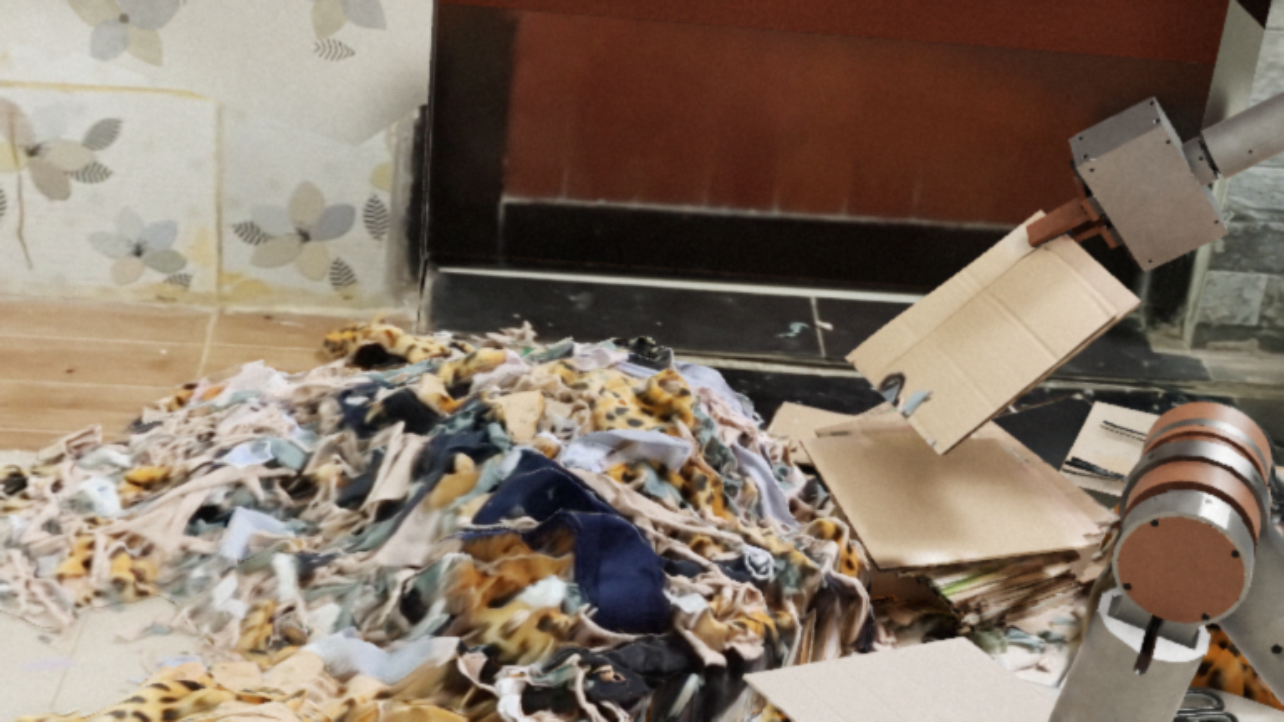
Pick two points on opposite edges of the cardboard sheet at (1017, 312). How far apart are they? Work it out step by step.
True span ≈ 21.9 cm
Endpoints: (894, 406), (1091, 257)
Apparent span = sqrt((1091 - 894)^2 + (406 - 257)^2) = 247 px
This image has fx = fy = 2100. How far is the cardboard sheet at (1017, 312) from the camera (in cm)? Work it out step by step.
Distance from the camera = focal length * true span / apparent span = 2100 * 21.9 / 247 = 186.2 cm
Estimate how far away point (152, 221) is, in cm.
225.3
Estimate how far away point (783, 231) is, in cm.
243.5
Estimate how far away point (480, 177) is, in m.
2.39
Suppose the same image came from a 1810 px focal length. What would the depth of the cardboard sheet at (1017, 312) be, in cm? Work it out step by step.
Distance from the camera = focal length * true span / apparent span = 1810 * 21.9 / 247 = 160.5 cm
